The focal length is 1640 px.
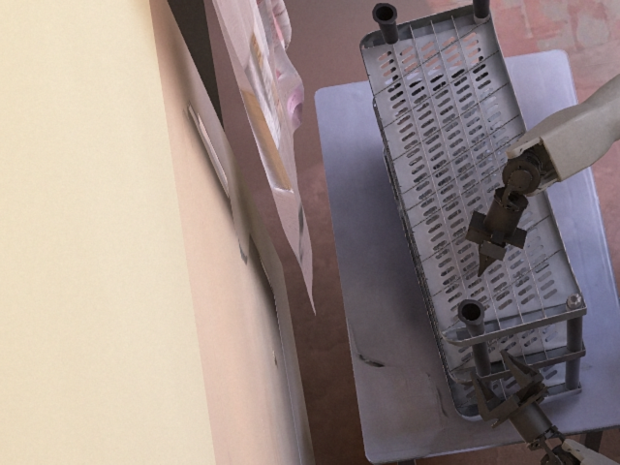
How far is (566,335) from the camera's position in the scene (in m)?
3.170

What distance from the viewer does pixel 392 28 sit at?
3.091 meters

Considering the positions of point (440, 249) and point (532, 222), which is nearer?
point (440, 249)

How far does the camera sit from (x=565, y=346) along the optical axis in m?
3.162

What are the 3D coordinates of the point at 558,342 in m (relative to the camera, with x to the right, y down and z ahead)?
(0.481, 0.213, 3.164)

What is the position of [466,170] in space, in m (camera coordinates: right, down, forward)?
(0.291, -0.115, 3.045)

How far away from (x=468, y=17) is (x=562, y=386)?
2.616ft

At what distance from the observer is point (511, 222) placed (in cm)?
284.7

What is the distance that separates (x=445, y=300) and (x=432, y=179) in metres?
0.241

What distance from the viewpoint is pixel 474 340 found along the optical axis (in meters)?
2.909

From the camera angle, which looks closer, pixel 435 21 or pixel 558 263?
pixel 558 263

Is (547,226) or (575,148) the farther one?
(547,226)

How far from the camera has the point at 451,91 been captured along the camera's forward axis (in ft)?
10.202

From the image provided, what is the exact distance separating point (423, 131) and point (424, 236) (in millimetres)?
216

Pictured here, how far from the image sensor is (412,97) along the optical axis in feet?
10.202

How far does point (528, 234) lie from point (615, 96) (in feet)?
1.632

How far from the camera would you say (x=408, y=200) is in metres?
3.028
